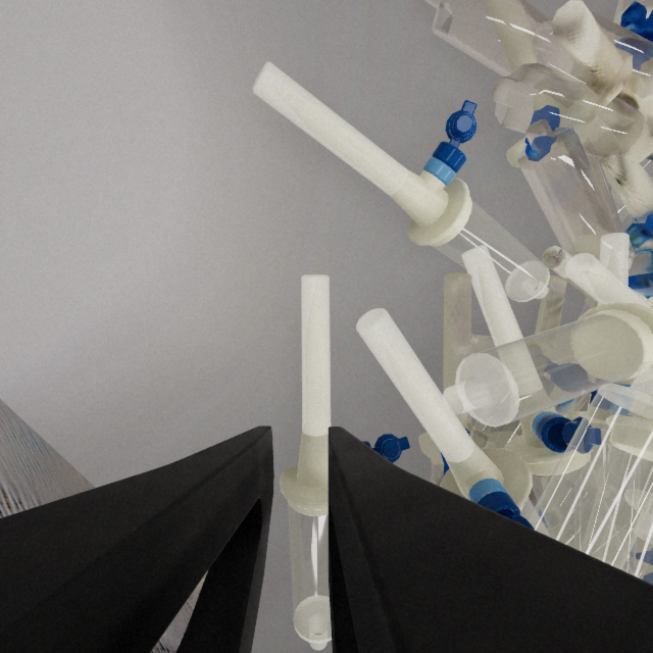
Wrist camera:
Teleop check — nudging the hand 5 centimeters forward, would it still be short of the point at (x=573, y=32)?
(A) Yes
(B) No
(B) No

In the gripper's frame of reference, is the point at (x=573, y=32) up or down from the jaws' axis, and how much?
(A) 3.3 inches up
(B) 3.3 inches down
(A) 3.3 inches up

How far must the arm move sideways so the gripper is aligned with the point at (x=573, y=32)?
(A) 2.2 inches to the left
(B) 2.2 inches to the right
(B) 2.2 inches to the right

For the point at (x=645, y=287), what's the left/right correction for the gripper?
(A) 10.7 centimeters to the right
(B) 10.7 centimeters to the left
(A) 10.7 centimeters to the right

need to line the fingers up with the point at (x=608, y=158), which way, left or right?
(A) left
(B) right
(B) right

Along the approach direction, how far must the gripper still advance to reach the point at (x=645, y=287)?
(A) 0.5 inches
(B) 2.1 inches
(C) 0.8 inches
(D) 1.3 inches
(B) 2.1 inches

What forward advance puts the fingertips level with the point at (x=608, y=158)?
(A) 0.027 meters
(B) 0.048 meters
(B) 0.048 meters

